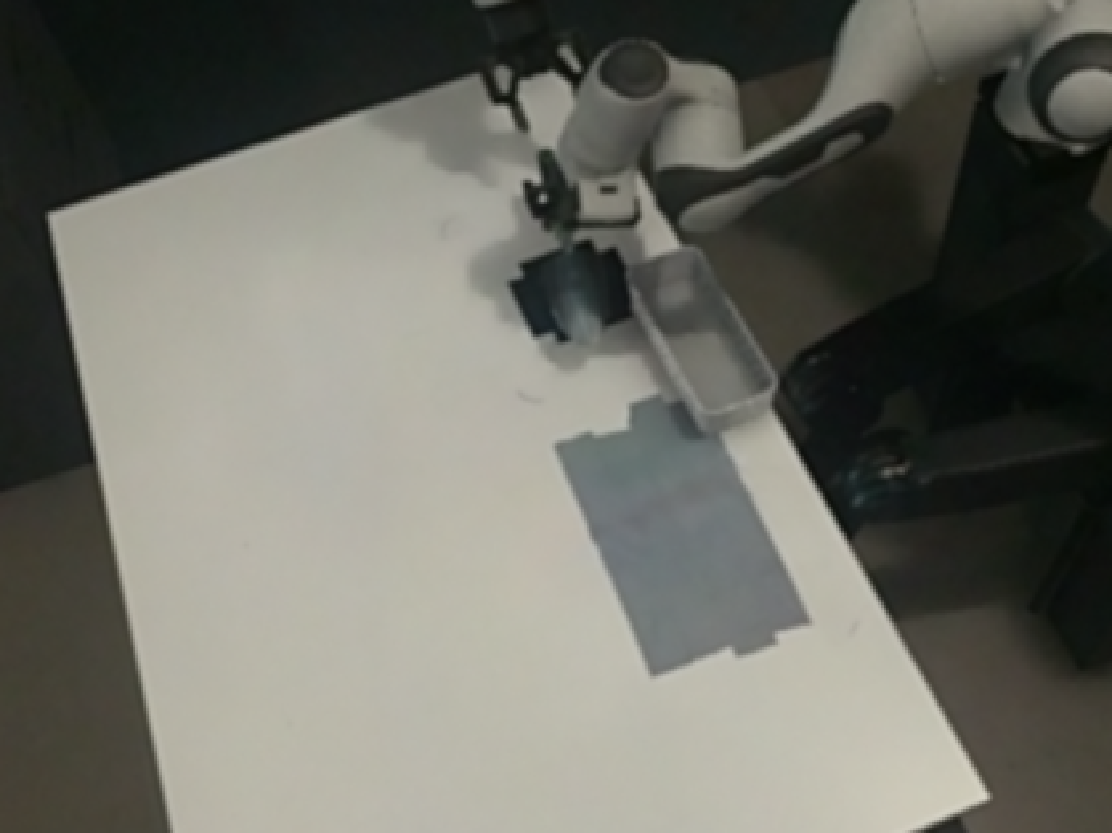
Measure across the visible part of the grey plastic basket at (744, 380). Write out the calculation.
Physical size ≈ 10.9 cm
Edge pixels: (661, 360), (740, 316)
Size in pixels = sqrt((740 - 661)^2 + (360 - 316)^2) = 90 px
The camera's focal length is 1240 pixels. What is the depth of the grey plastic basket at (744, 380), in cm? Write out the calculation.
Distance from the camera = focal length * physical size / size in pixels = 1240 * 10.9 / 90 = 150.2 cm
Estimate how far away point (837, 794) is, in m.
1.26
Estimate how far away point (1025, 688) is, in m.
2.07
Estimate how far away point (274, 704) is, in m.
1.35
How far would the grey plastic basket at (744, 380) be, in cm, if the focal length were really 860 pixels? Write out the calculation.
Distance from the camera = focal length * physical size / size in pixels = 860 * 10.9 / 90 = 104.2 cm
